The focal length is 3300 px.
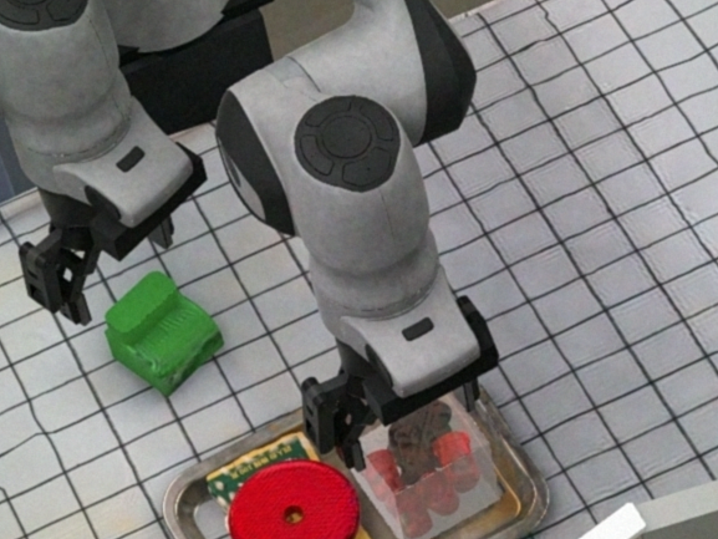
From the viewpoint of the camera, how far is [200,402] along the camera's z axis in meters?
2.536

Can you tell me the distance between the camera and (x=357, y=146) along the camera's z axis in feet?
6.992

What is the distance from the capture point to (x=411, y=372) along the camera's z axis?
2.203 meters

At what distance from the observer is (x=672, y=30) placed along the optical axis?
269.2cm

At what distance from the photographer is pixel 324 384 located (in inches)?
90.96

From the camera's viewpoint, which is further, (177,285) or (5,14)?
(177,285)

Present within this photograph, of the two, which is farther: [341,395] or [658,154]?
[658,154]

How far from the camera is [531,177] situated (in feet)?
8.602

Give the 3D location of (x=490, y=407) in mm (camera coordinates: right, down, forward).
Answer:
(99, 104, 2477)

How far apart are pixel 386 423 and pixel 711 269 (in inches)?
16.24

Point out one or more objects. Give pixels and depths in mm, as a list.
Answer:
- green toy block [142, 319]: 2521 mm

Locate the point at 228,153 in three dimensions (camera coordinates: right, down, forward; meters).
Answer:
(-0.087, -0.077, 2.209)

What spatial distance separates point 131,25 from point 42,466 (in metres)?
0.412

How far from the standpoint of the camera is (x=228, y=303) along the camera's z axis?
2.589 m

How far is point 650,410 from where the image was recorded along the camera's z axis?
8.127 feet

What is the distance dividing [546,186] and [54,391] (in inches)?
16.54

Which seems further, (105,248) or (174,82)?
(174,82)

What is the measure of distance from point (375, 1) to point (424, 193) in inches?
5.56
